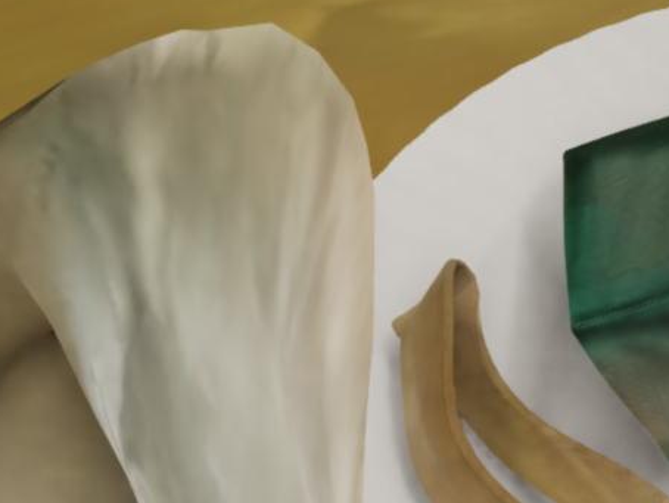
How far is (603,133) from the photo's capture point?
0.24 metres

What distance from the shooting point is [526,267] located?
22.6cm

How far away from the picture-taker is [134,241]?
0.13 meters

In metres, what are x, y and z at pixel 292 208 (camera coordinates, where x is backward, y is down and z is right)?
(-0.106, -0.003, -0.003)

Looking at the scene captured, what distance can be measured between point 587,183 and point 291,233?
0.365 feet

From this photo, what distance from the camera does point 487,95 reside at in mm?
249

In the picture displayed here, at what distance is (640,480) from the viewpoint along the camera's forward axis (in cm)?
18.7

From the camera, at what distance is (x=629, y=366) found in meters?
0.19

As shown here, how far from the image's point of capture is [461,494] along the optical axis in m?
0.18

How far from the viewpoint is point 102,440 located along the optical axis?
0.16 m

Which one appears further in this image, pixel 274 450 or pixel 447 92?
pixel 447 92

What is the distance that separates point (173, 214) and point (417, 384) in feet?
0.22

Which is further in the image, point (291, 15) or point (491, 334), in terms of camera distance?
point (291, 15)

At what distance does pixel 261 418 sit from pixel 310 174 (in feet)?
0.07

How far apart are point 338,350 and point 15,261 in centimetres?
7.3

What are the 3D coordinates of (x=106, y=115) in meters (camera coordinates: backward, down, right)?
(-0.133, -0.012, -0.020)

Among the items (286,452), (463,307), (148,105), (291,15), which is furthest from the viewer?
(291,15)
